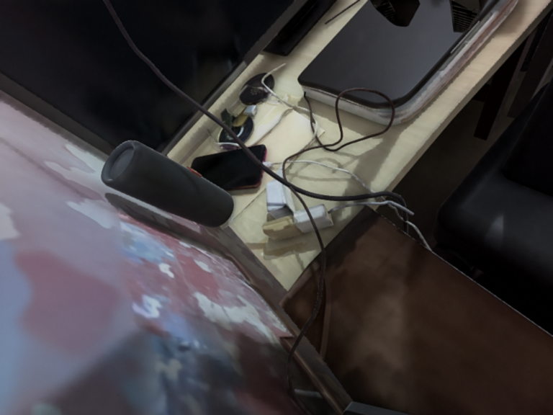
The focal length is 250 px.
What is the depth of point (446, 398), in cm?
18.9
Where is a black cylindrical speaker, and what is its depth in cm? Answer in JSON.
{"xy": [148, 177], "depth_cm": 28.2}
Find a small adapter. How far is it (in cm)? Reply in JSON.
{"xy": [304, 223], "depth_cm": 31.1}
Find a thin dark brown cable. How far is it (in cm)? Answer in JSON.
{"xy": [322, 272], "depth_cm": 22.5}
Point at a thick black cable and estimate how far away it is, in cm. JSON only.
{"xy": [317, 195], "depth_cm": 30.4}
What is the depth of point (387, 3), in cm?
25.1
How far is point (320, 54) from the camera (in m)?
0.423
